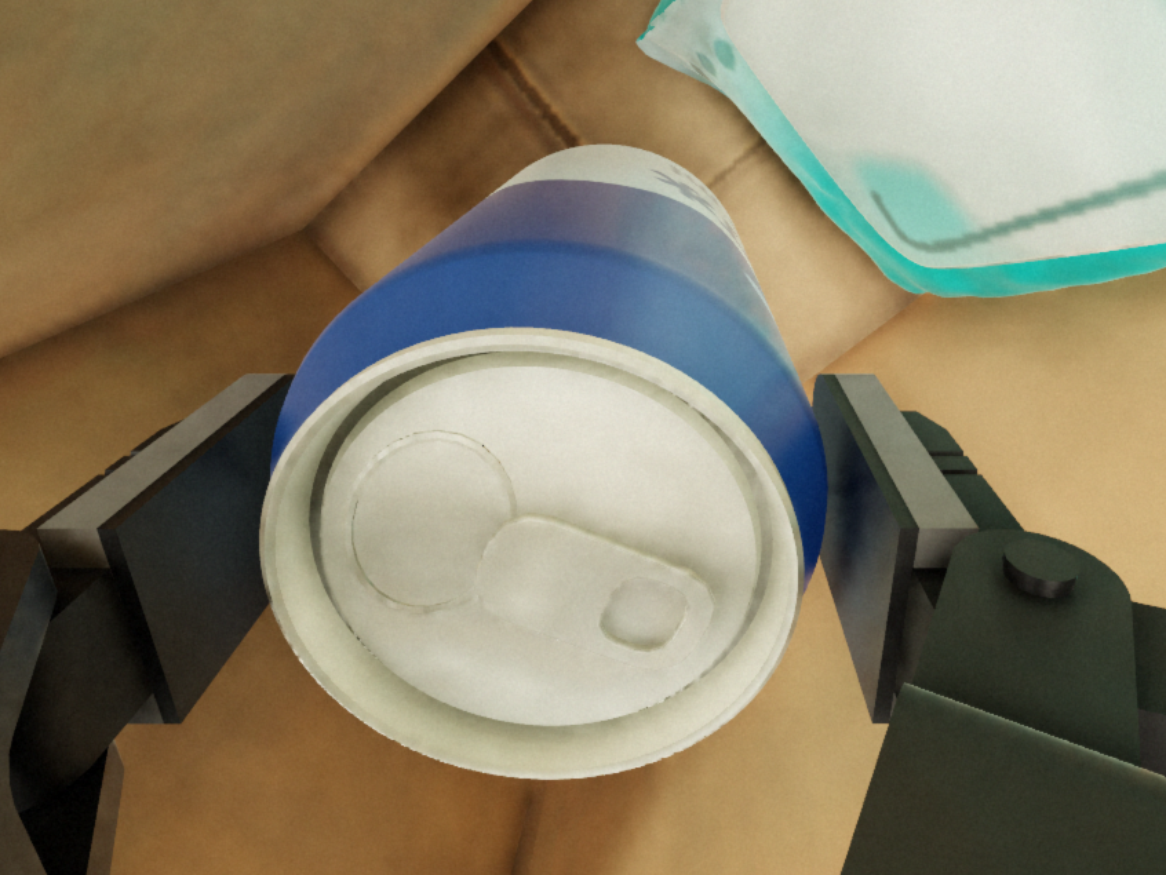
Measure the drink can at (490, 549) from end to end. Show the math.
Actual size ≈ 6.2 cm
Edges: (318, 682), (778, 328)
Size in the image = √((778 - 318)² + (682 - 328)²) = 580 px
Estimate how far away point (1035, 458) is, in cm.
13.1
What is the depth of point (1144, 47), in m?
0.08
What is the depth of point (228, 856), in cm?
10.6
